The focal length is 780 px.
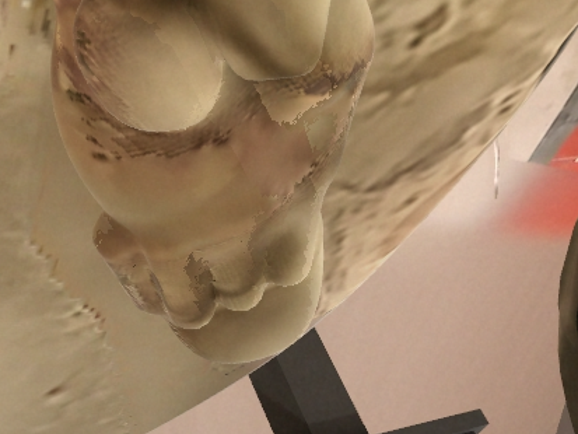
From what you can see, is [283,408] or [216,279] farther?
[283,408]

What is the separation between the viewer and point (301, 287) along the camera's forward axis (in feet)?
0.665

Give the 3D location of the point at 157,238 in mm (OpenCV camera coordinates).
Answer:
(-27, 4, 159)

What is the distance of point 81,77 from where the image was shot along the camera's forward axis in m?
0.136

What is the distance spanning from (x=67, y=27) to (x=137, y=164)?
0.089 ft

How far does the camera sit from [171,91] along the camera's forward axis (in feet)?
0.397

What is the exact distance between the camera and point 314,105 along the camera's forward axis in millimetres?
147

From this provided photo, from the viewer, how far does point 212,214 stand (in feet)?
0.499

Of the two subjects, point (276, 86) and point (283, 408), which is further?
point (283, 408)

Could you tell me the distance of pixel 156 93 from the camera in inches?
4.76

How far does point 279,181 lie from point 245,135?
0.017 metres

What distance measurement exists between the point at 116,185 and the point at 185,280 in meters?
0.034

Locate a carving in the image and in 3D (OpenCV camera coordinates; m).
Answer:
(207,171), at (-0.015, -0.008, 0.144)

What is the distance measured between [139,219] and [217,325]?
0.059 m

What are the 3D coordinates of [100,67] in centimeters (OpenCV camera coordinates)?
(-2.9, -2.3, 11.8)

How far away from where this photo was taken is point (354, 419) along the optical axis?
0.521 metres

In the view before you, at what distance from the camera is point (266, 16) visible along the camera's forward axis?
0.115m

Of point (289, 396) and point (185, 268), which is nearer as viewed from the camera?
point (185, 268)
